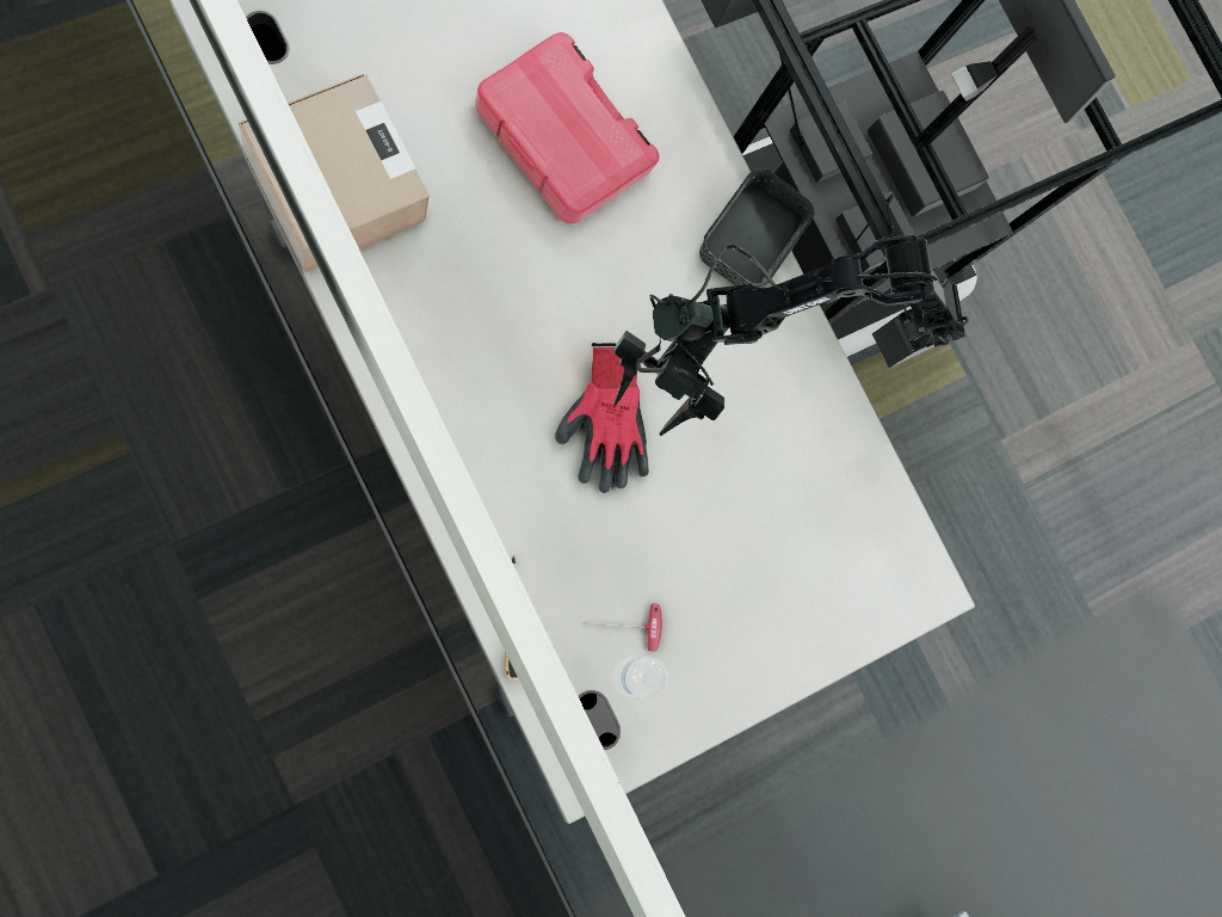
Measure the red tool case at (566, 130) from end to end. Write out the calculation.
Physical size ≈ 29.0 cm
Edges: (513, 61), (616, 195)
Size in the image = √((616 - 513)² + (195 - 61)²) = 169 px
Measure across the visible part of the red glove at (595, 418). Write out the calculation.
Physical size ≈ 13.9 cm
Edges: (559, 423), (640, 412)
Size in the image = √((640 - 559)² + (423 - 412)²) = 82 px
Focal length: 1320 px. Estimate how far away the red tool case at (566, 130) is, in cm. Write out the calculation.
Distance from the camera = focal length × physical size / size in the image = 1320 × 29.0 / 169 = 226.5 cm
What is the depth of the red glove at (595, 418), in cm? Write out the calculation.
Distance from the camera = focal length × physical size / size in the image = 1320 × 13.9 / 82 = 223.8 cm
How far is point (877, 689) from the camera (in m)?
3.022
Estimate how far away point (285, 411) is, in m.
2.881
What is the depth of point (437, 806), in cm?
279.2
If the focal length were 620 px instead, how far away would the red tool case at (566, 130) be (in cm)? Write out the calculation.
Distance from the camera = focal length × physical size / size in the image = 620 × 29.0 / 169 = 106.4 cm
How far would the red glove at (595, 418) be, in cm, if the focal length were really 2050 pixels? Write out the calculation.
Distance from the camera = focal length × physical size / size in the image = 2050 × 13.9 / 82 = 347.5 cm
